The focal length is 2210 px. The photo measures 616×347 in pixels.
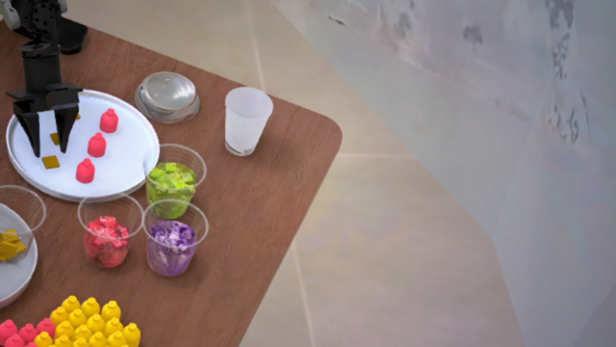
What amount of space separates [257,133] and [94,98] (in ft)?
0.89

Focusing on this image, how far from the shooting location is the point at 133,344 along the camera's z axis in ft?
10.39

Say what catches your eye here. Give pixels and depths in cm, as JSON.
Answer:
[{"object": "small pink bottle", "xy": [82, 174], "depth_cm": 336.7}, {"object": "white container", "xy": [240, 111], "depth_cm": 350.6}]

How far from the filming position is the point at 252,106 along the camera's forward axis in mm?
3500

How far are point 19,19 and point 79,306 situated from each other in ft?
1.48

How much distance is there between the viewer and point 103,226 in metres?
3.29

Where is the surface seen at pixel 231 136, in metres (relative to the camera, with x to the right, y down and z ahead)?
(-0.120, -0.058, 3.476)

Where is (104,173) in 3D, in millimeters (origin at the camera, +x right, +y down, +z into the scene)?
(-314, 1, 3404)

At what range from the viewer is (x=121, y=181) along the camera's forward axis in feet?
11.15

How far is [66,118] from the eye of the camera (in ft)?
10.99

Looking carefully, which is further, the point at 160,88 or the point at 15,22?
the point at 160,88

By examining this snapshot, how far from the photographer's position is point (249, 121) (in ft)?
11.27

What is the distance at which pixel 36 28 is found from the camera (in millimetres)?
3306

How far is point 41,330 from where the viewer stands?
313.8cm

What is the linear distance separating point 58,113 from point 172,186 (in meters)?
0.21

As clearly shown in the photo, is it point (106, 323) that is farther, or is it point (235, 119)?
point (235, 119)

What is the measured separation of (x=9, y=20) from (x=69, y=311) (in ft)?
1.51

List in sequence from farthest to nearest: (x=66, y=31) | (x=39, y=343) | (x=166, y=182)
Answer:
(x=66, y=31) → (x=166, y=182) → (x=39, y=343)
